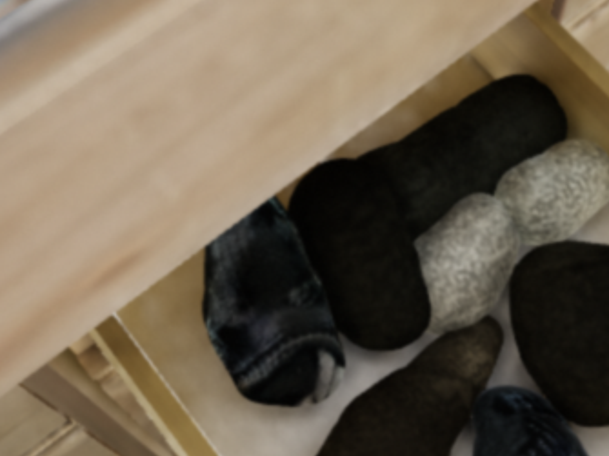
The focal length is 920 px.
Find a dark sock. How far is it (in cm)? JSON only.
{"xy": [266, 346], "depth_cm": 51.6}
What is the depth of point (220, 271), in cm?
52.0
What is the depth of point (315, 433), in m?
0.57
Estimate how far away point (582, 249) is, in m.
0.55
